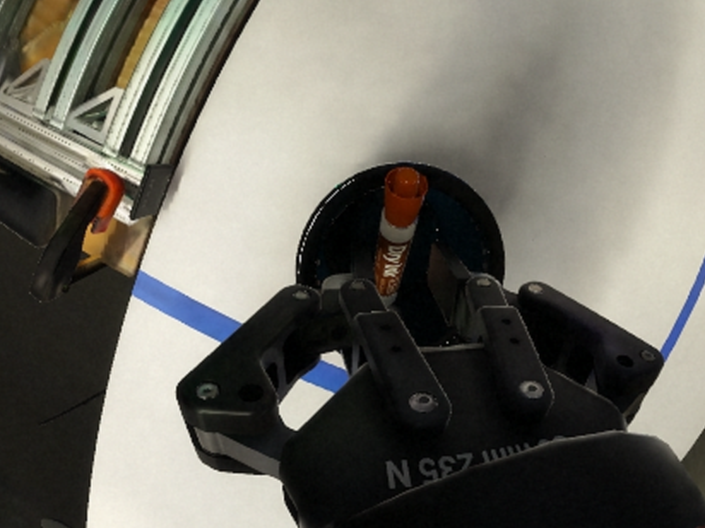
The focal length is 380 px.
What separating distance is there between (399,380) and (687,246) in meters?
0.400

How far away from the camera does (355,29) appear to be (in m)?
0.229

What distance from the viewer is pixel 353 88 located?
24.0 cm

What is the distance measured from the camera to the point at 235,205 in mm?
255

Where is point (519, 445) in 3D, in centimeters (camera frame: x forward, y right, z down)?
(6.9, 3.5, 3.9)

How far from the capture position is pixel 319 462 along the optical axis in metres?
0.067

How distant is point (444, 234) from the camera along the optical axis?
0.248 meters

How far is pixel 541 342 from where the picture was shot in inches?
5.21

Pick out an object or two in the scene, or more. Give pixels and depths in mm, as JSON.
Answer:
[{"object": "orange brown marker", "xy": [389, 245], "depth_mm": 184}]

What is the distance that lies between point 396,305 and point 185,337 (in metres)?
0.164

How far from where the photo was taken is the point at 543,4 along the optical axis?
228 mm

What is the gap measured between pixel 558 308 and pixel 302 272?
0.361ft

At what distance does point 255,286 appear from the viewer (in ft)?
0.887

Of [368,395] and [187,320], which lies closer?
[368,395]

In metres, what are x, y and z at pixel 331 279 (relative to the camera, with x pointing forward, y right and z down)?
(0.140, -0.008, 0.006)

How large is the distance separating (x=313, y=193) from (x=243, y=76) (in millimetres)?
97

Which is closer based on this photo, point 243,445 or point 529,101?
point 243,445
